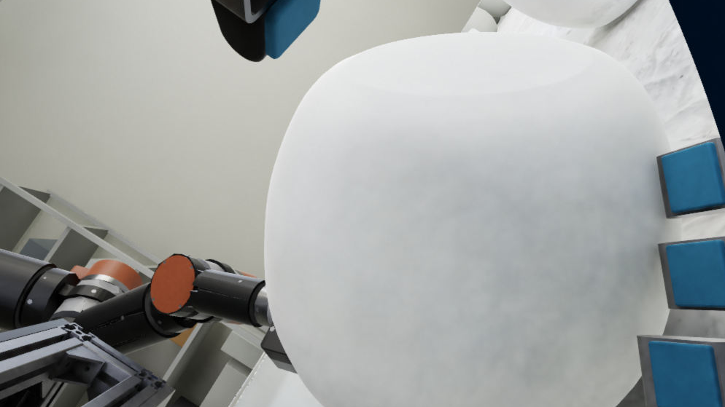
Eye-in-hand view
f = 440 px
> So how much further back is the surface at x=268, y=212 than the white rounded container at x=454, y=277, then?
6.9 centimeters
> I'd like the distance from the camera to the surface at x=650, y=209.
17.7 centimeters
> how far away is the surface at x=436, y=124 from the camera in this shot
16.7 centimeters
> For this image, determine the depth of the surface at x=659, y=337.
16.3 centimeters
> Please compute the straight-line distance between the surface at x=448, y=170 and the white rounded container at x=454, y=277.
3.9 centimeters
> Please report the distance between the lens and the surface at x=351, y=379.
19.8 centimeters
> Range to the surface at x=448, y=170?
16.2 centimeters
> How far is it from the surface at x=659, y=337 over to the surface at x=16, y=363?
39.9 centimeters
